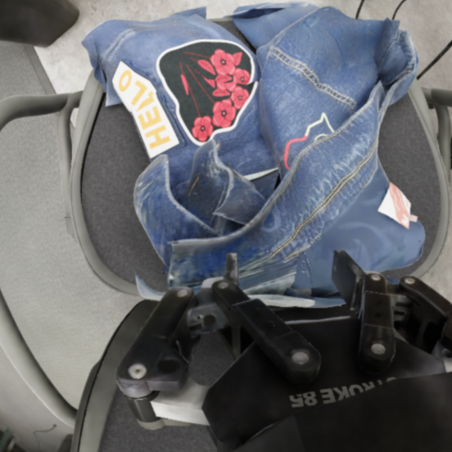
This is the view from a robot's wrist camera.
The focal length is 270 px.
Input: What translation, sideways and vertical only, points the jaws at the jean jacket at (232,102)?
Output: Left: 3.5 centimetres; up: 12.3 centimetres.
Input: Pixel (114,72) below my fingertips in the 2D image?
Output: No.
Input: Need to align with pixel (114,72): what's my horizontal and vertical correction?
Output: Left: 18.0 centimetres; up: 17.6 centimetres.
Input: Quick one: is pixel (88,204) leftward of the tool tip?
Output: Yes.
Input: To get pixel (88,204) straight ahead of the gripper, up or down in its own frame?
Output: Up.
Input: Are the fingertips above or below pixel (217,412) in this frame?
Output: Above.
